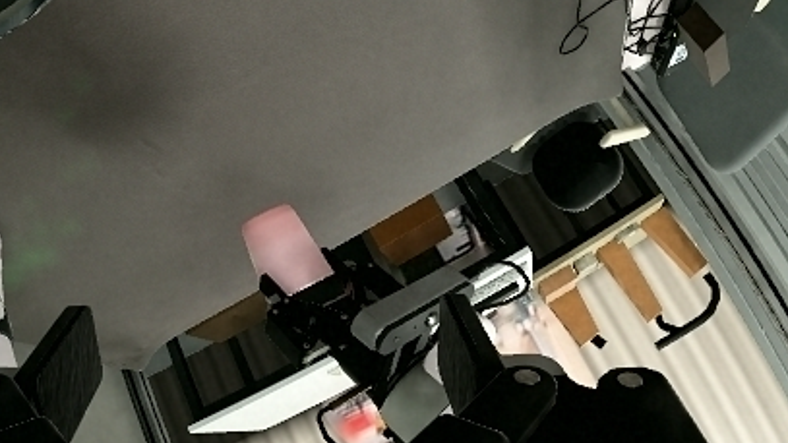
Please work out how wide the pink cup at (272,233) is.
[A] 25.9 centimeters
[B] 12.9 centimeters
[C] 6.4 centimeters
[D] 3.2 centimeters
C
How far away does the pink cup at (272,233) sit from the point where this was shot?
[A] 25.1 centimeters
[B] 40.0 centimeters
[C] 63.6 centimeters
C
